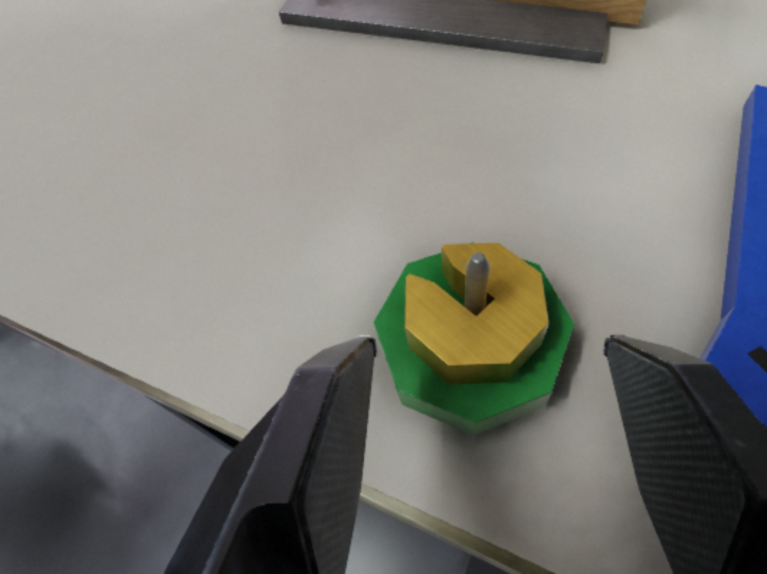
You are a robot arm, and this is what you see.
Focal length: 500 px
Need the left-right offset of pixel 690,347 wrt the fingertips.

right: 6.0 cm

Up or down, in the image from the gripper's camera, to point the fingers at pixel 407,374?

down

Please report the up or down distance, in the wrist camera image, between the gripper's pointing line and the weight at pixel 471,348.

down: 1.0 cm

Please say if pixel 407,374 is on the left or right of the tool.

left

